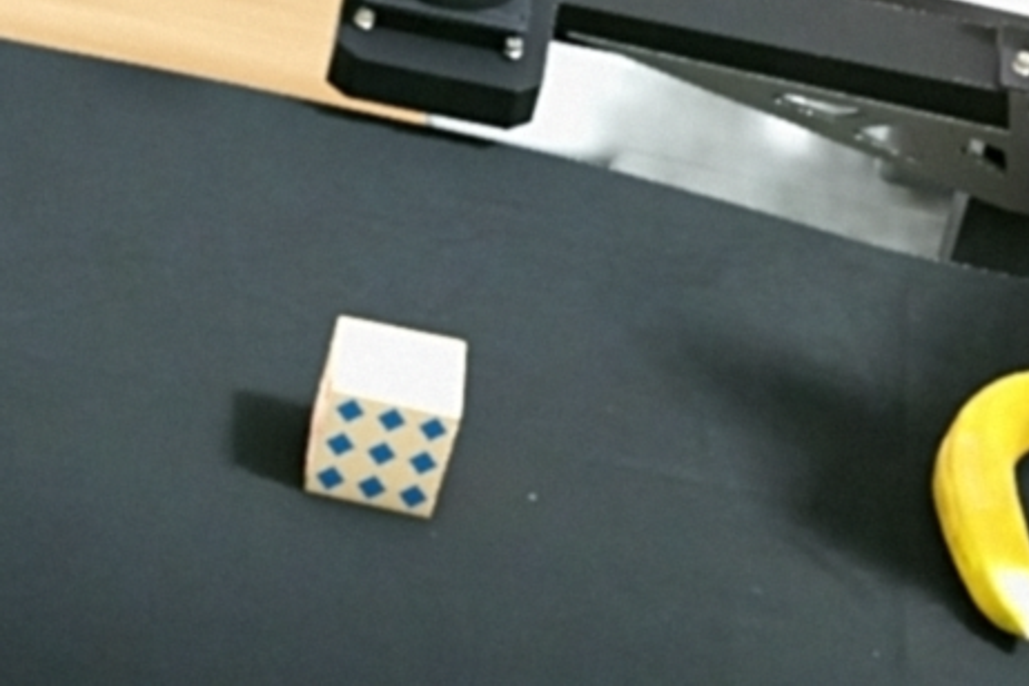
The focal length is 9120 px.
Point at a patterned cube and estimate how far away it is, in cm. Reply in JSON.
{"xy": [370, 435], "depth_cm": 395.8}
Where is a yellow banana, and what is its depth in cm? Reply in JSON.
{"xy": [1012, 589], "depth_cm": 400.5}
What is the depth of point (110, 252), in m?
4.088
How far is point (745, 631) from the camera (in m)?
3.971
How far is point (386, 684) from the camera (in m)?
3.872
